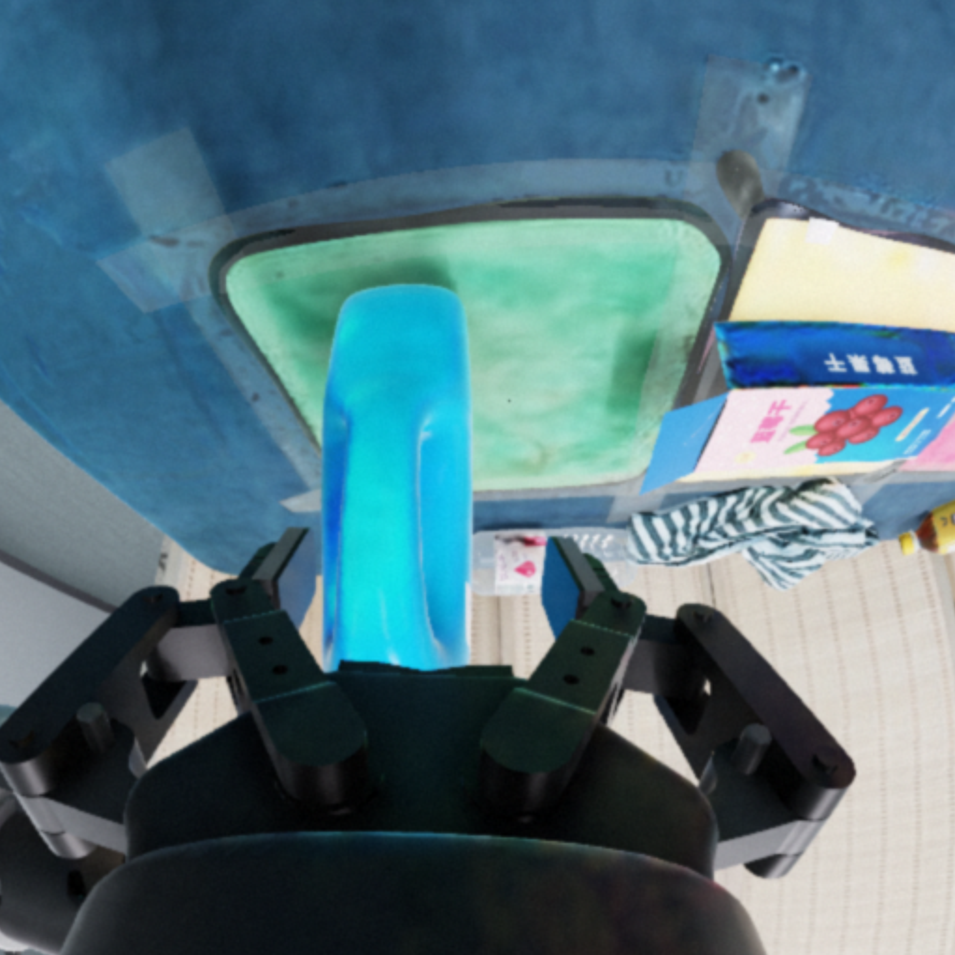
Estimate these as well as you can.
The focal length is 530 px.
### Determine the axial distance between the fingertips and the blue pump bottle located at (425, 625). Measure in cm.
1.4 centimetres

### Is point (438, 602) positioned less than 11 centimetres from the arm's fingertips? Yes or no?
Yes

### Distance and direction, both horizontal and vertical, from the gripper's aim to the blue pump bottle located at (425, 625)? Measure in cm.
0.2 centimetres left / 3.1 centimetres down

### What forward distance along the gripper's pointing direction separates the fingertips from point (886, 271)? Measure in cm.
10.9 centimetres

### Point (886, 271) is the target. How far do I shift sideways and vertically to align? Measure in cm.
27.3 centimetres right / 13.2 centimetres up

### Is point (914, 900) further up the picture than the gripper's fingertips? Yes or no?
No

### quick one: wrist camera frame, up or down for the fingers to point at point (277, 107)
Up

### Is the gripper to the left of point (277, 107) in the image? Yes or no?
No

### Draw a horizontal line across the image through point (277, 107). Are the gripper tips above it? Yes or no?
No

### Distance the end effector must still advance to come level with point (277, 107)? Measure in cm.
7.8 centimetres

